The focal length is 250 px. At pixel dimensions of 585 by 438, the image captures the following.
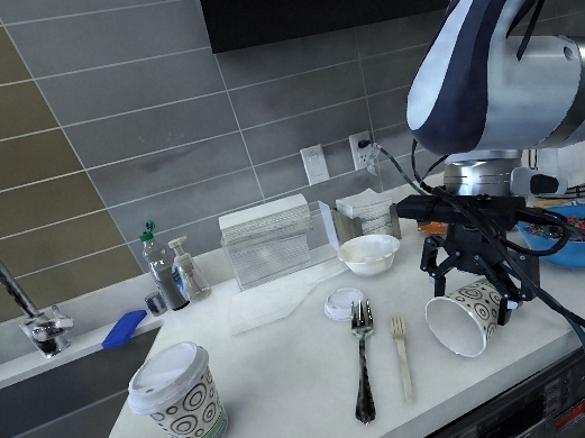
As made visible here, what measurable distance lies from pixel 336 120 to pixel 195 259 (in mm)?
600

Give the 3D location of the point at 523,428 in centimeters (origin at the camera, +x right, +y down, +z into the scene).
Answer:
(32.6, 29.5, 30.3)

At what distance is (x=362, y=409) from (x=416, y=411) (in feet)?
0.21

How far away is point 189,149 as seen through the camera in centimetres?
73.5

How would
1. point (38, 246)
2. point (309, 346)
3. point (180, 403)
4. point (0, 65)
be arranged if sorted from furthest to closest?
point (38, 246) → point (0, 65) → point (309, 346) → point (180, 403)

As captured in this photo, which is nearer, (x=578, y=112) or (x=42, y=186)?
(x=578, y=112)

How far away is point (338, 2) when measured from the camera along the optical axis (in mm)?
589

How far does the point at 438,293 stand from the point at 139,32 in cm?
86.2

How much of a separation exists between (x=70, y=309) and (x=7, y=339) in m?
0.16

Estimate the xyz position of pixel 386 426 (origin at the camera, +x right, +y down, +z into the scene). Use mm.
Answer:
(114, 247, 275)

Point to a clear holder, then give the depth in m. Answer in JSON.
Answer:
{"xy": [265, 255], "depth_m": 0.699}

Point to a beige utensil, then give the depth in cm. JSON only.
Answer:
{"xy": [399, 339], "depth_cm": 37.2}

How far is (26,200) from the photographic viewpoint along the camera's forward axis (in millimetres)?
696

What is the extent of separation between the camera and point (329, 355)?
40.1 centimetres

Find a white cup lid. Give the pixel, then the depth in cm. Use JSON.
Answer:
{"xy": [334, 307], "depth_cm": 48.5}

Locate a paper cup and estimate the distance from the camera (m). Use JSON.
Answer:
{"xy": [472, 308], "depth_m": 0.302}

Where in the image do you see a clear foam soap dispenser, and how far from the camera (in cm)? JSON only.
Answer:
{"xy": [193, 291], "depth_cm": 71.6}

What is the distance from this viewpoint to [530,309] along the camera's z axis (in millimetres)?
352

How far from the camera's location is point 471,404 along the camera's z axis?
0.29m

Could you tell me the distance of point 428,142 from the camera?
0.24m

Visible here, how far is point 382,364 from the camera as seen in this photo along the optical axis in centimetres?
35.2

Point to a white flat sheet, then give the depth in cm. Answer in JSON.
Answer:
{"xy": [284, 298], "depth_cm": 60.6}

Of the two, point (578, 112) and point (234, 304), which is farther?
point (234, 304)
